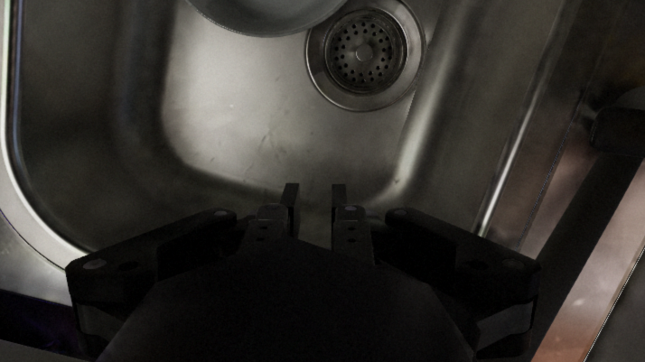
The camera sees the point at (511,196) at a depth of 11 inches.
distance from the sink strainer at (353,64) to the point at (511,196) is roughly 9 inches
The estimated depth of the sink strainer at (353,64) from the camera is 17 inches.
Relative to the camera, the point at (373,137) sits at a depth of 17 inches.
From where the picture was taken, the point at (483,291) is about 4 inches away.
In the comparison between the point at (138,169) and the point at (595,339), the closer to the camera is the point at (595,339).
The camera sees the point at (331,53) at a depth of 17 inches.
